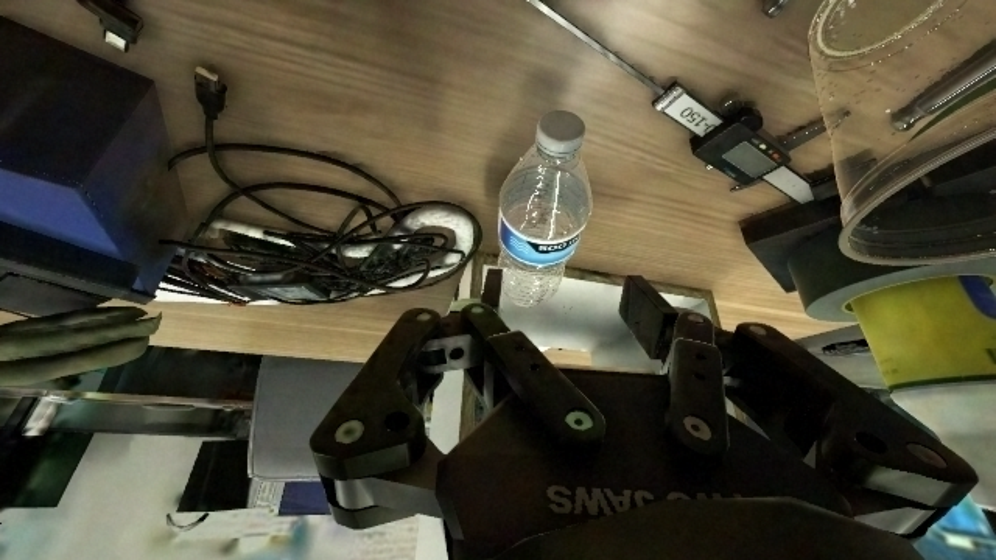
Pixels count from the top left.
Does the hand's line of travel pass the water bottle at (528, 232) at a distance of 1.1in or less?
yes

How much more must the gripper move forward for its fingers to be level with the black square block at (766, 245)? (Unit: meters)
roughly 0.13m

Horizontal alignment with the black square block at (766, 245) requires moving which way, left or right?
right

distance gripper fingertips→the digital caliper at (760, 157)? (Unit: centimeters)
roughly 17cm

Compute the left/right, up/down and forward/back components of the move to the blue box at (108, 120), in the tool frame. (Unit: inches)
9in left, then 3in up, then 2in forward

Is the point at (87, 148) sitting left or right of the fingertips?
left

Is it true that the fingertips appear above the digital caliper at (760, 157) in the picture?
no

